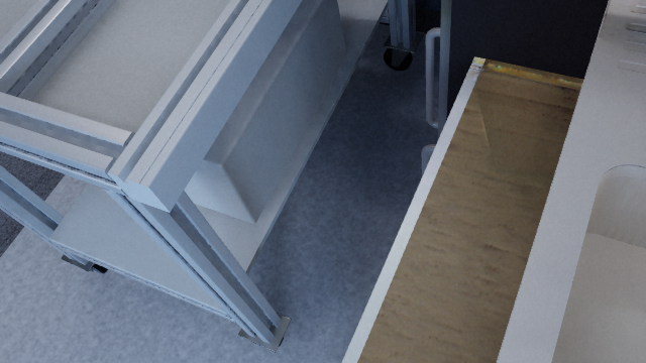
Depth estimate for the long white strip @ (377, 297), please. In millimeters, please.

440mm

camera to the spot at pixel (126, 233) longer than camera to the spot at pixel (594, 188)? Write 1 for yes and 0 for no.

1

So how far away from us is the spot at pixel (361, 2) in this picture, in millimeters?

998mm

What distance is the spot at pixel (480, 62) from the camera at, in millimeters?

552mm

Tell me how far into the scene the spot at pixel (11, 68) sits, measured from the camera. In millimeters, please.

490mm

